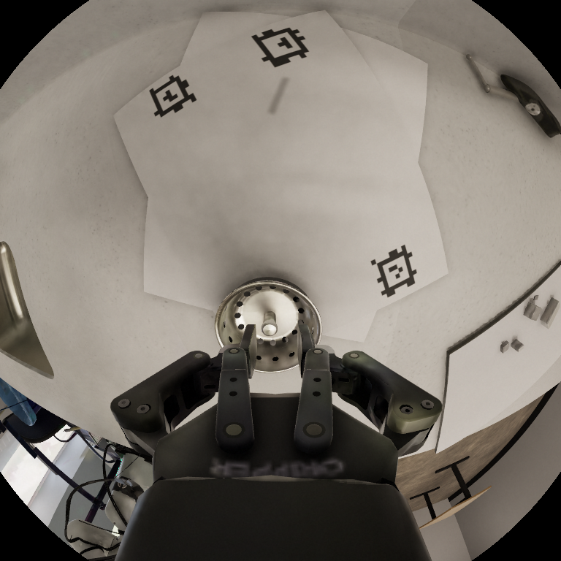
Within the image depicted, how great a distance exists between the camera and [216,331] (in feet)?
0.56

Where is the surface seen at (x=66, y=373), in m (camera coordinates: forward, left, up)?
(0.249, 0.352, -0.153)

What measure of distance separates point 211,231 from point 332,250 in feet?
0.32

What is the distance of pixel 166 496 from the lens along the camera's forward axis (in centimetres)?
2.6

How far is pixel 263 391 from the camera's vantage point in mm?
236

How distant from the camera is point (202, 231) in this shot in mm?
177

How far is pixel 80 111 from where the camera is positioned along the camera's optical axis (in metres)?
0.13

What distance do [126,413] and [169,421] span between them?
0.03m

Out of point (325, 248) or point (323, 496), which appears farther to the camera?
point (325, 248)

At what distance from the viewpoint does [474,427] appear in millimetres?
283

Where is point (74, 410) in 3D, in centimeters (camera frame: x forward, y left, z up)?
(28.6, 41.4, -26.0)

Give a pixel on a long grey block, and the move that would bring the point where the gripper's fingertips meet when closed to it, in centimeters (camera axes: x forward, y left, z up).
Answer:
(542,318), offset (3.4, -41.8, -1.9)

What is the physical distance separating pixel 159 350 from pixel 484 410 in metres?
0.54

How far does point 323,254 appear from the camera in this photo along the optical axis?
18.3cm

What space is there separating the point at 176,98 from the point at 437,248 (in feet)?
0.86

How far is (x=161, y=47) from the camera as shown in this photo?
0.12 metres

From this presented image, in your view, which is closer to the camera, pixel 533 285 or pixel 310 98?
pixel 310 98

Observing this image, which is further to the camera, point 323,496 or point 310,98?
point 310,98

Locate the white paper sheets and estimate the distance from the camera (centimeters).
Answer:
(302, 202), 16.9 centimeters
